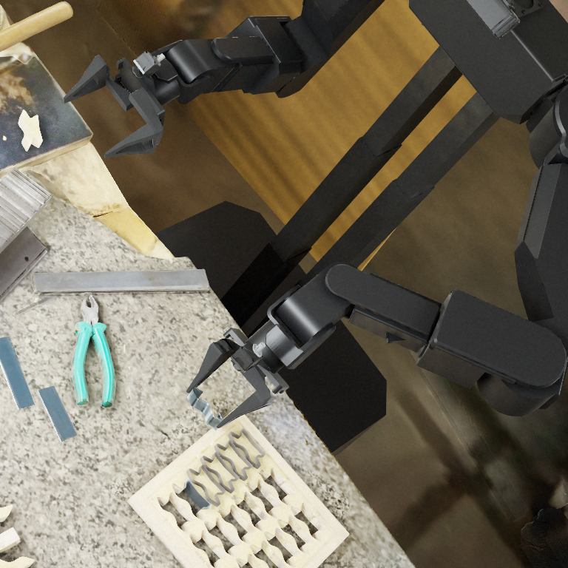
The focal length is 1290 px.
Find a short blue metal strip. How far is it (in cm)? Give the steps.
Position in the image: (66, 433)
Edges: (45, 387), (68, 438)
Apparent span = √((68 − 45)² + (438 − 387)²) = 56 px
Real span ≈ 7.3 cm
Depth = focal length × real span / apparent span = 1290 × 7.3 / 56 = 168.2 cm
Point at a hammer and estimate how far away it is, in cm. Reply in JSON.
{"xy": [55, 12], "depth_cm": 194.0}
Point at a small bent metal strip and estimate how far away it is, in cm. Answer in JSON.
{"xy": [197, 393], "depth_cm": 168.4}
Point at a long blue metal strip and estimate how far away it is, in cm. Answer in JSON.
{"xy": [15, 384], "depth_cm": 162.7}
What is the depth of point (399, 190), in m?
2.176
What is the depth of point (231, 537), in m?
1.649
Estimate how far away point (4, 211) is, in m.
1.663
